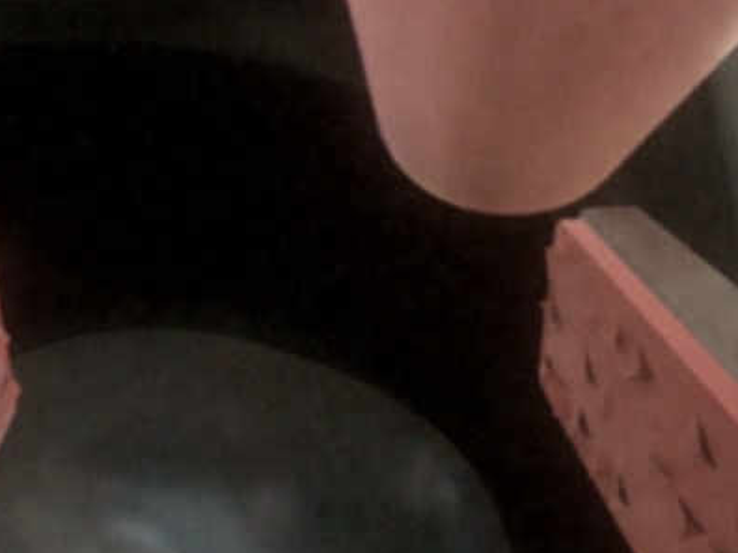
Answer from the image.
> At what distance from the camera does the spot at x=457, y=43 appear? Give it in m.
Depth: 0.130 meters.
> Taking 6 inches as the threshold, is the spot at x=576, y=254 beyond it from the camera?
No.
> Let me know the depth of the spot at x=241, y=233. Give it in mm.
I'd say 397 millimeters.
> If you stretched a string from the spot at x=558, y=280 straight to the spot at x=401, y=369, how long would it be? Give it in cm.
36.0 centimeters
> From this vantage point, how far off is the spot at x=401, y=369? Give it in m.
Its depth is about 0.431 meters.
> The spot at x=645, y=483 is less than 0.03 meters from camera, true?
No.
